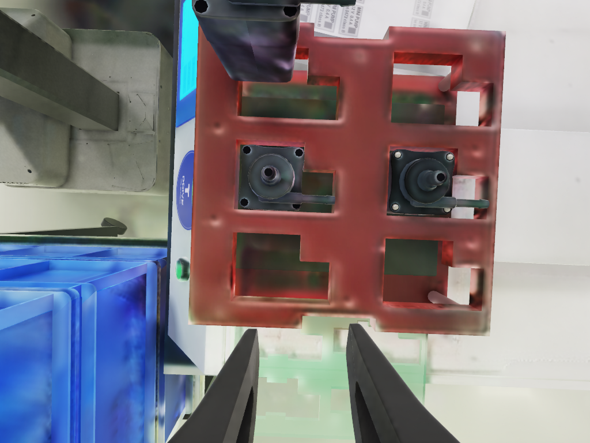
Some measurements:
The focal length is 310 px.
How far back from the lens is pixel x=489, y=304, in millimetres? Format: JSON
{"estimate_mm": 208}
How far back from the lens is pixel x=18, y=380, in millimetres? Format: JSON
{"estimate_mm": 243}
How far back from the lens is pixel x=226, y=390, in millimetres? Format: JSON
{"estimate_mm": 66}
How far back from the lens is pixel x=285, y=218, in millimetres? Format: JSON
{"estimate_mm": 206}
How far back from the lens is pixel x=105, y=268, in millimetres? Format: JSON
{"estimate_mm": 453}
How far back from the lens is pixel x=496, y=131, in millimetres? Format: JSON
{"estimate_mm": 205}
